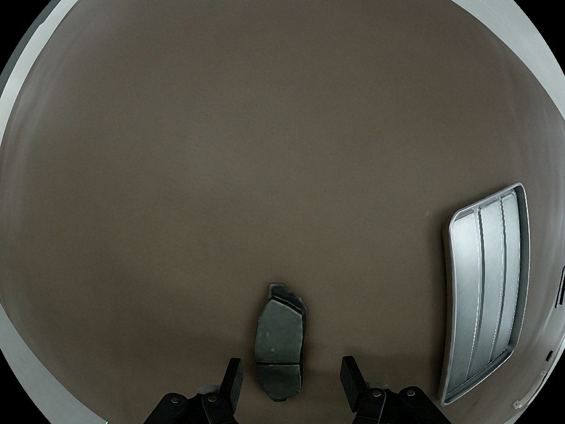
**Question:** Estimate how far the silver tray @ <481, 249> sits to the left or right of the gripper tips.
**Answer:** About 177 mm right.

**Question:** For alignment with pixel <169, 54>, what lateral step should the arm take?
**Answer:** Close to 112 mm left.

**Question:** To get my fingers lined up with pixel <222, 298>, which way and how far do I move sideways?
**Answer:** Approximately 50 mm left.

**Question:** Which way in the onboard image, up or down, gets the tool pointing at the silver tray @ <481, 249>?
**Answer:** Shift up.

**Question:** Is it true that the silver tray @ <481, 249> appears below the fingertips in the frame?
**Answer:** No.

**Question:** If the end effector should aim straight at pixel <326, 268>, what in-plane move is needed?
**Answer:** You'd go 24 mm right and 69 mm up.

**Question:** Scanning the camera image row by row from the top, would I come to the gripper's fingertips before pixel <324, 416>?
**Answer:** Yes.

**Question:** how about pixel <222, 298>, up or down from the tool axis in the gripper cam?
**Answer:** The gripper should go up.

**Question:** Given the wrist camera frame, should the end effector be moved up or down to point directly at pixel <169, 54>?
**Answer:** Move the hand up.

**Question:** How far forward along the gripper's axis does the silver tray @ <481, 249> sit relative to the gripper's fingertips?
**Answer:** 9 mm from the fingertips.

